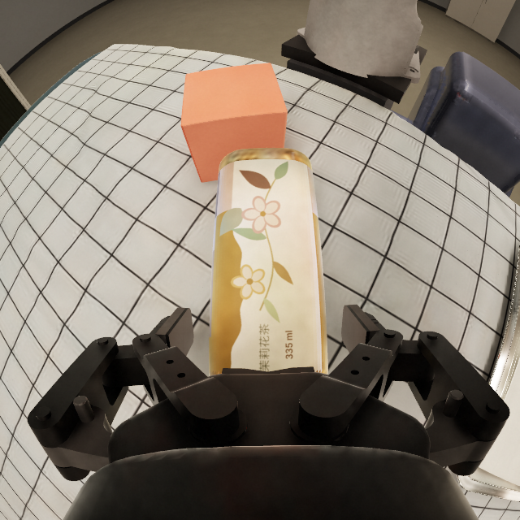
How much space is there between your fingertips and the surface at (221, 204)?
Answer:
7.0 centimetres.
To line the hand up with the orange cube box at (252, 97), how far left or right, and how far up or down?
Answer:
Left by 1.0 centimetres, up by 14.3 centimetres.
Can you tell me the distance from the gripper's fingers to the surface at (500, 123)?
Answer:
44.2 centimetres.
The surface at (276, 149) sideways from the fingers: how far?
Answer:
Right by 0.6 centimetres.
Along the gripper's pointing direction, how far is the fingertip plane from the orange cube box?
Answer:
3.8 centimetres.
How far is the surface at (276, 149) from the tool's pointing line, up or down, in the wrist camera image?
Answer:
Up by 9.9 centimetres.
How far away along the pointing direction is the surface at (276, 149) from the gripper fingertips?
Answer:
2.1 centimetres.
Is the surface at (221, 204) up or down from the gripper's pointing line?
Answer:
Up.
